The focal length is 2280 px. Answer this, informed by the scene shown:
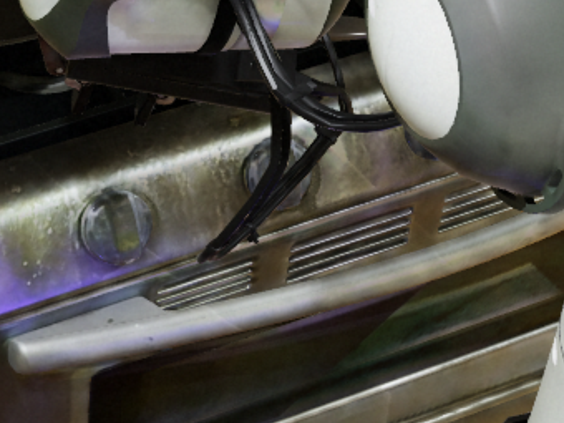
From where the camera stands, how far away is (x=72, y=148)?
5.081 feet

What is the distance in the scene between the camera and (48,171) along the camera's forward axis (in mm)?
1532

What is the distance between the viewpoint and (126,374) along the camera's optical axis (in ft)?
5.426

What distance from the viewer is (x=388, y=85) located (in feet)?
2.756

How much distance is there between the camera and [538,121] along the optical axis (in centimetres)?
80.9

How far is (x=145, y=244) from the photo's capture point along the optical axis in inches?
61.20

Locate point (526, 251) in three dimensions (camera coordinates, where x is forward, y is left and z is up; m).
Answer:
(1.797, -0.189, -0.031)

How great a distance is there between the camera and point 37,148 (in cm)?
156.2

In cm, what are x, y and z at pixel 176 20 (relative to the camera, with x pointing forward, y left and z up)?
(117.9, 5.4, 9.9)

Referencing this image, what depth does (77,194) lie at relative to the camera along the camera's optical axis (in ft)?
5.019

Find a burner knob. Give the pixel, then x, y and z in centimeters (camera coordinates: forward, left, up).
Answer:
(108, 224), at (153.0, 11.6, -0.9)
